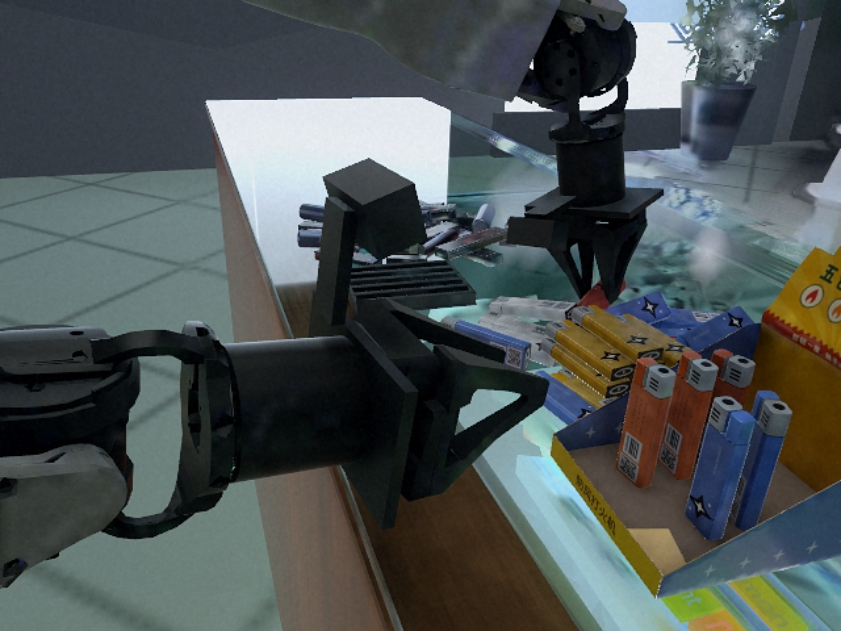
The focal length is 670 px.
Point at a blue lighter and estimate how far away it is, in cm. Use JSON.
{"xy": [728, 438], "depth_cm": 36.1}
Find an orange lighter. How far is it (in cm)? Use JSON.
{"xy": [647, 417], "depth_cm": 40.7}
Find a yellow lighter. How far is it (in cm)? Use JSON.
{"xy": [613, 368], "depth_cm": 49.5}
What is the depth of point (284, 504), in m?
1.01
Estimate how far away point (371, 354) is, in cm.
27.7
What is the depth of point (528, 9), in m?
0.49
